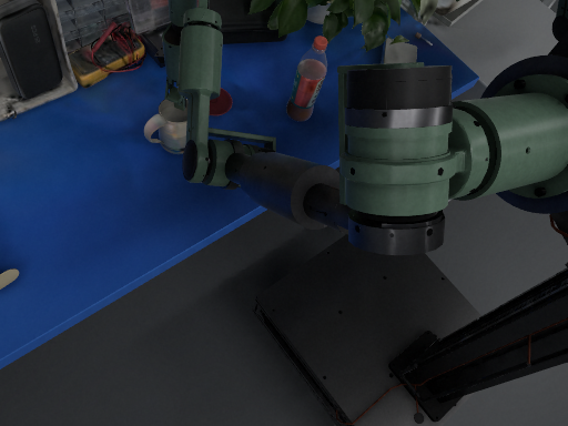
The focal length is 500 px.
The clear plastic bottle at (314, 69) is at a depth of 1.055 metres.
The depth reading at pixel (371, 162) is 0.394 metres.
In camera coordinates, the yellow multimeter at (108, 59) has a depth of 1.132 metres.
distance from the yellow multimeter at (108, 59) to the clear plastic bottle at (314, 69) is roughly 0.473 metres
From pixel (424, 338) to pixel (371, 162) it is 1.156 metres.
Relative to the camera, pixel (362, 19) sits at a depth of 1.113 metres.
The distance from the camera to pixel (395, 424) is 1.312 metres.
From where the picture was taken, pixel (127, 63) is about 1.169 metres away.
